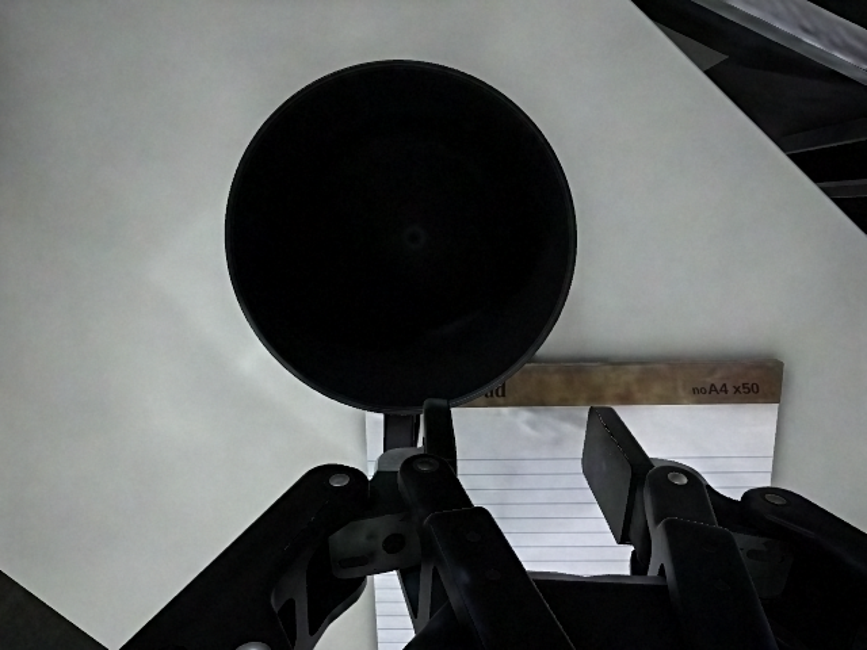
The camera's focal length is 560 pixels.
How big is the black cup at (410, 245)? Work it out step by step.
Physical span ≈ 13.0 cm
Endpoints: (275, 110), (526, 362)
Apparent span = √((526 - 275)² + (362 - 110)²) = 356 px
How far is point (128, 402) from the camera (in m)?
0.312
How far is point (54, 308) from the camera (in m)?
0.303
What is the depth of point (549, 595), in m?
0.092
